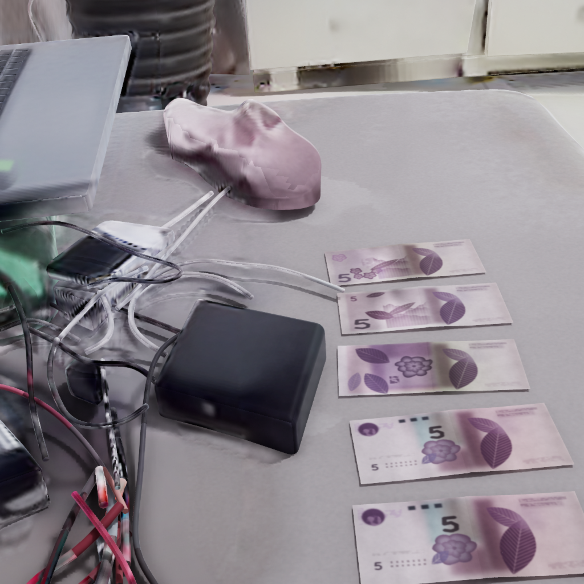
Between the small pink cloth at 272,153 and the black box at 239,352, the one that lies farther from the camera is the small pink cloth.
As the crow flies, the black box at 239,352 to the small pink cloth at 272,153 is 0.30 meters.
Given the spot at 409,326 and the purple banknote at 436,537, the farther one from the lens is the spot at 409,326.
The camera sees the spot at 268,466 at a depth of 0.58 meters.
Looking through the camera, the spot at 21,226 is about 0.74 meters away.
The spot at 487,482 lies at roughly 0.56 meters from the camera.
